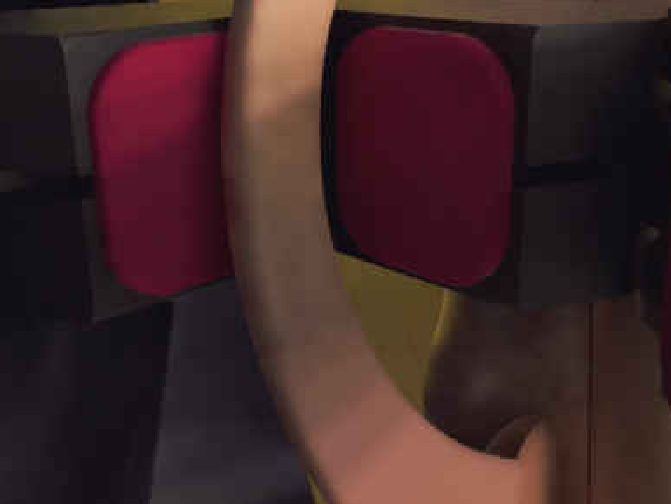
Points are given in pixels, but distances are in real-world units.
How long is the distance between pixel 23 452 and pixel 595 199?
615mm

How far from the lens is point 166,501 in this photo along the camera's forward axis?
1085 mm

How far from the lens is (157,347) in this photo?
1.02m

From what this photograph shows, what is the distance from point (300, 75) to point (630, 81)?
42 millimetres

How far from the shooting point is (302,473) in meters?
1.09

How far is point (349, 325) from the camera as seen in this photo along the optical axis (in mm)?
121

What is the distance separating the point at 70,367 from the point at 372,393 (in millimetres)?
661

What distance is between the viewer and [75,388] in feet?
2.49

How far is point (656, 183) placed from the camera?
11.2cm

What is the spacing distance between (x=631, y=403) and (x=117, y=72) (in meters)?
0.10

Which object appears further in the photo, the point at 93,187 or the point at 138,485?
the point at 138,485

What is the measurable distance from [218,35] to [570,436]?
0.303ft

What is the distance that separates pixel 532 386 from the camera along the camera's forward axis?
163mm

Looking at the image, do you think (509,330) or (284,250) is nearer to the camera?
(284,250)

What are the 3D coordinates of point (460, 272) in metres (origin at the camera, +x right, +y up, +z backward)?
(0.017, -0.003, -0.120)

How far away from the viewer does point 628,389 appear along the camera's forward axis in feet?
0.47

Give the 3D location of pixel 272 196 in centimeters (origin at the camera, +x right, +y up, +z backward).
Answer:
(-0.8, 0.7, -11.2)

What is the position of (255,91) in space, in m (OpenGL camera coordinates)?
(-0.010, 0.020, -0.111)

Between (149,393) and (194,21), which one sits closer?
(194,21)

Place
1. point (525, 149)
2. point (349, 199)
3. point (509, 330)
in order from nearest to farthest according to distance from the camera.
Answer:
point (525, 149) < point (349, 199) < point (509, 330)

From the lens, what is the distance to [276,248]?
112mm

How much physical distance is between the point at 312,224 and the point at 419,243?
0.02 meters

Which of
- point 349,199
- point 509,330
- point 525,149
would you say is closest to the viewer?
point 525,149
